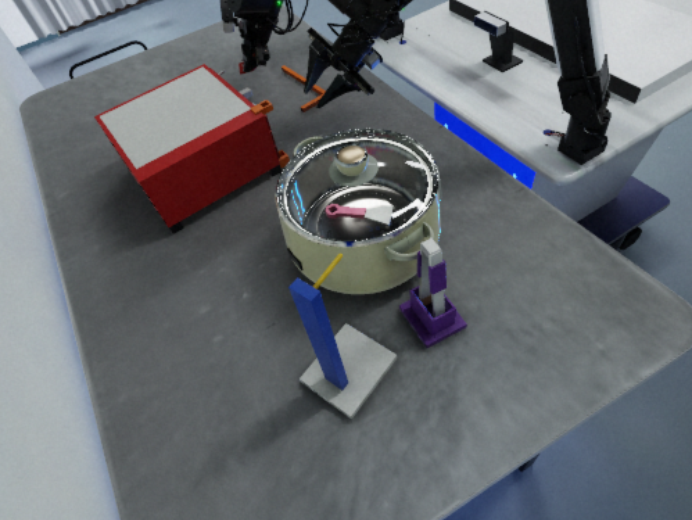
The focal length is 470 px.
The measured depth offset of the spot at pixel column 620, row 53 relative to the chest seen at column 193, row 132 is five inches.
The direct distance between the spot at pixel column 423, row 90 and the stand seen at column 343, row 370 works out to twenty-seven inches.
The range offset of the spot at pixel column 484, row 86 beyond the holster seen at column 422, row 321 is thirteen inches.
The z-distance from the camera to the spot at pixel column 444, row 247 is thirty inches.
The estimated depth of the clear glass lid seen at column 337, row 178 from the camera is twenty-six inches.
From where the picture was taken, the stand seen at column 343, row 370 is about twenty-four inches away.
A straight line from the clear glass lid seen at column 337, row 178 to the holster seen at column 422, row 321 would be nine inches long.
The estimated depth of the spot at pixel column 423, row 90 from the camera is forty-one inches.
